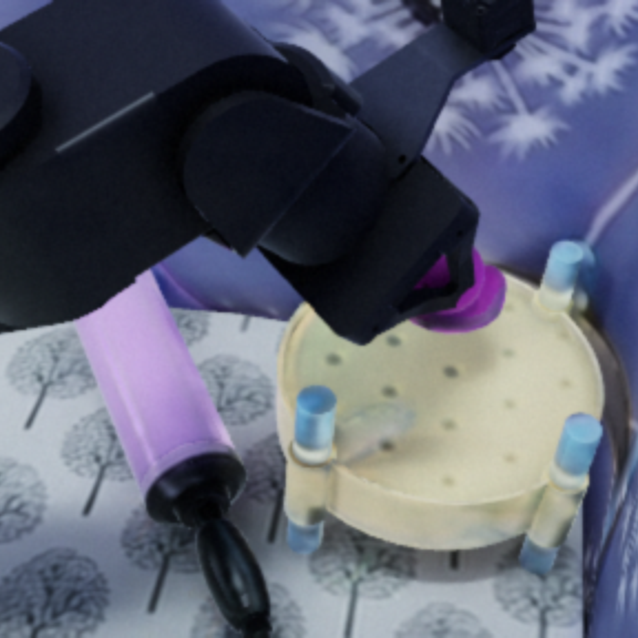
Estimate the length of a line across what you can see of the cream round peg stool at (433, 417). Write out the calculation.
True size ≈ 15.7 cm
Edge pixels: (276, 431), (604, 403)
Size in the image = sqrt((604 - 276)^2 + (431 - 403)^2) = 329 px
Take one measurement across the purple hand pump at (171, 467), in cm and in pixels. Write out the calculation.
True size ≈ 4.7 cm
Edge pixels: (135, 482), (232, 443)
Size in the image = sqrt((232 - 135)^2 + (482 - 443)^2) = 105 px
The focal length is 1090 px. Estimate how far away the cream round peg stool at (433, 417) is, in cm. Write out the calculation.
Distance = focal length * true size / size in the image = 1090 * 15.7 / 329 = 52.0 cm
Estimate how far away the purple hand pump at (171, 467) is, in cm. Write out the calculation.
Distance = focal length * true size / size in the image = 1090 * 4.7 / 105 = 48.8 cm
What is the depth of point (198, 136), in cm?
29.7
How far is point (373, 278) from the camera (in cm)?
38.2
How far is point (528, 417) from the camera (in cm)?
51.7
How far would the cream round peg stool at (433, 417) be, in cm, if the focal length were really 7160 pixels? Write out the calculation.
Distance = focal length * true size / size in the image = 7160 * 15.7 / 329 = 341.7 cm
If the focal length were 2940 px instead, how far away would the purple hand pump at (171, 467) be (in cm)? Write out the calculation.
Distance = focal length * true size / size in the image = 2940 * 4.7 / 105 = 131.6 cm
